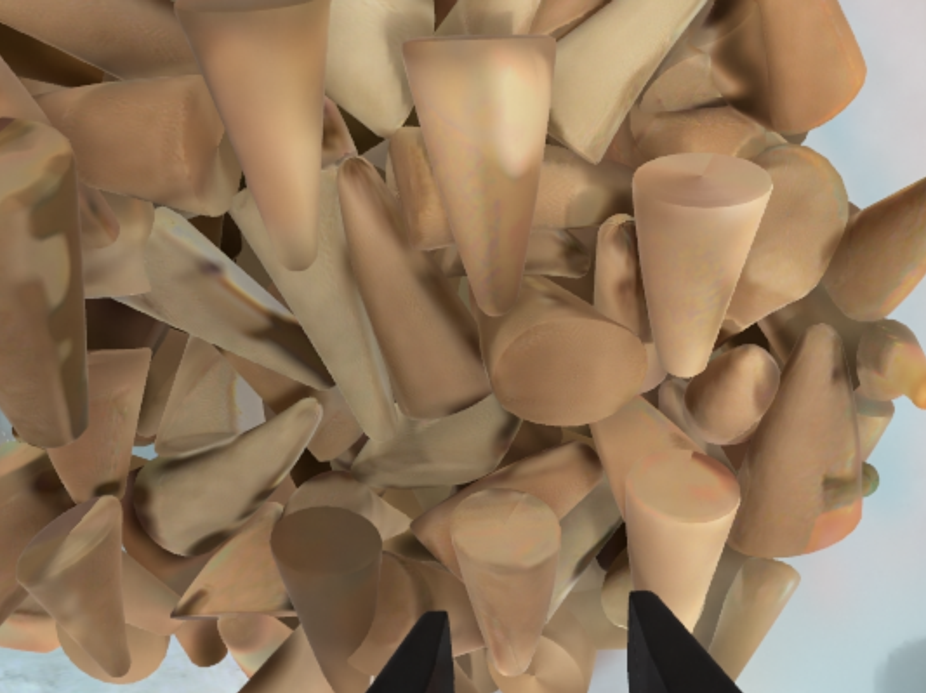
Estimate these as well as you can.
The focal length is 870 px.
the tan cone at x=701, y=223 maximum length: 25 mm.
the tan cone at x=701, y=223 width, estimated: 14 mm.
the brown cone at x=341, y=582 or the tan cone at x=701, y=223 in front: The tan cone.
